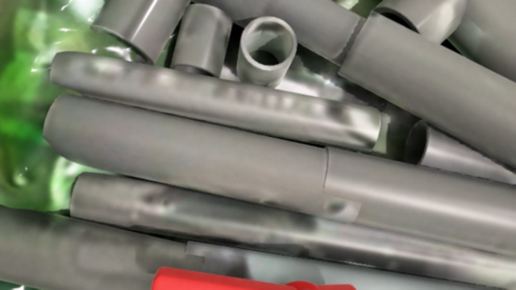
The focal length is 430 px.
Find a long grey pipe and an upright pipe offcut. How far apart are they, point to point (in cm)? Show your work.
Long grey pipe: pixel (263, 172), depth: about 14.7 cm
Upright pipe offcut: pixel (276, 43), depth: about 17.2 cm
Difference in the image plane: about 5.0 cm
Depth difference = 17.2 - 14.7 = 2.5 cm
Straight-line distance = sqrt(difference in the image plane^2 + depth difference^2) = sqrt(5.0^2 + 2.5^2) = 5.6 cm
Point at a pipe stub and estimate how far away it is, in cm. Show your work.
Pixel: (195, 48)
Opposite edges: (178, 34), (227, 45)
Apparent size = sqrt((227 - 178)^2 + (45 - 34)^2) = 50 px
Physical size: about 1.9 cm
Distance from the camera = focal length * physical size / apparent size = 430 * 1.9 / 50 = 16.3 cm
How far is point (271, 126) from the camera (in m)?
0.163
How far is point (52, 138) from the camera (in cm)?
14.7
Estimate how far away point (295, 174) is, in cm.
14.7
